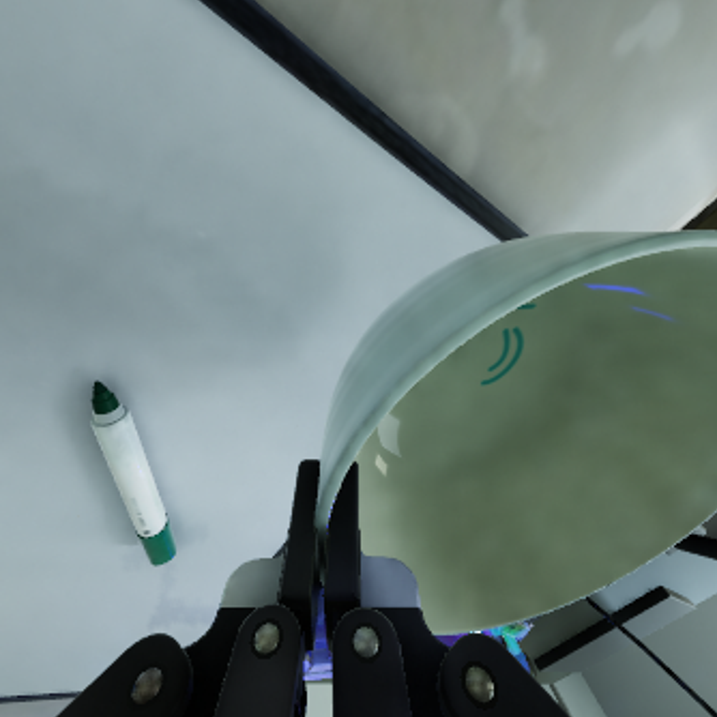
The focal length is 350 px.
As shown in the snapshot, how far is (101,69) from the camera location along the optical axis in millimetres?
110

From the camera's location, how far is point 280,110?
0.427 ft

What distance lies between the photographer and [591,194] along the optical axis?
20.2 cm

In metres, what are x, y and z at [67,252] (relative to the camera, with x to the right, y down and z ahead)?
(-0.126, -0.048, 0.139)

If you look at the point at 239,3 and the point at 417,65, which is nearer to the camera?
the point at 239,3

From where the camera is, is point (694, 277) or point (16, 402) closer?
point (694, 277)

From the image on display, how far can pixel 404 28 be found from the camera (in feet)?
0.441

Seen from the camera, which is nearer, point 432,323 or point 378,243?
point 432,323

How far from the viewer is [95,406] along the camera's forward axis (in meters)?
0.171

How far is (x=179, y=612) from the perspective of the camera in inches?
12.93

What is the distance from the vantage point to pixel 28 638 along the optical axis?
29.3 cm

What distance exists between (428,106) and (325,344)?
0.130 m

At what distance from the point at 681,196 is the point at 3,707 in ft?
2.465

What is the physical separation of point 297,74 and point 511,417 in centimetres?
18.0

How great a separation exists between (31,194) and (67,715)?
0.531 feet

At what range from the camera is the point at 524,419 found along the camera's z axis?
0.179m

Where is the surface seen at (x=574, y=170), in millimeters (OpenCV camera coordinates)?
(120, -109, 191)
